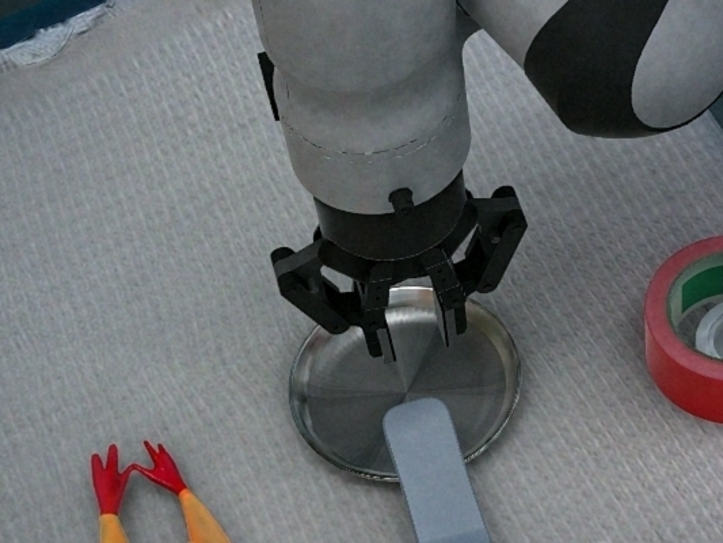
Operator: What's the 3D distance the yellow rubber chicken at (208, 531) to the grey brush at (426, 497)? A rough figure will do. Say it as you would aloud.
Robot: Thirteen centimetres.
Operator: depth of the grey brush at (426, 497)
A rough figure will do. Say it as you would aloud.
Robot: One hundred three centimetres.
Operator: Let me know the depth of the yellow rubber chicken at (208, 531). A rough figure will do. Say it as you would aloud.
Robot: One hundred six centimetres.
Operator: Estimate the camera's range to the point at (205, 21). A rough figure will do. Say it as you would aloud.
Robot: One hundred thirty-four centimetres.
